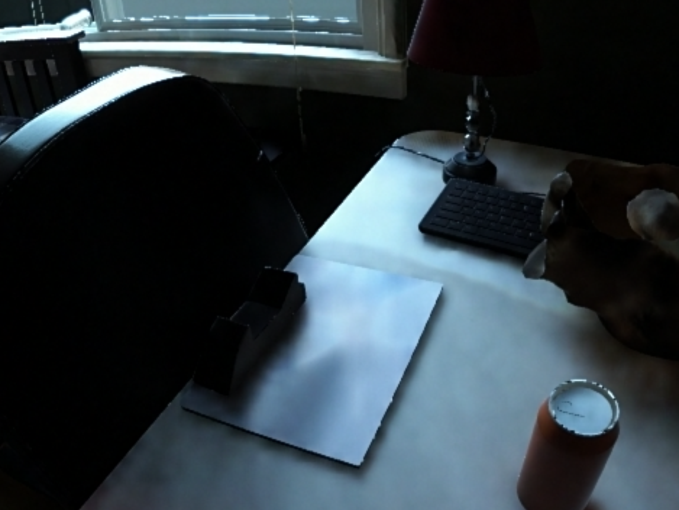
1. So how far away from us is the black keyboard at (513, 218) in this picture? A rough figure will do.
82 cm
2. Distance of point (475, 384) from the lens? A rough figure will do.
60 cm
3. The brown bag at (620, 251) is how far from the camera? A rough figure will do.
58 cm
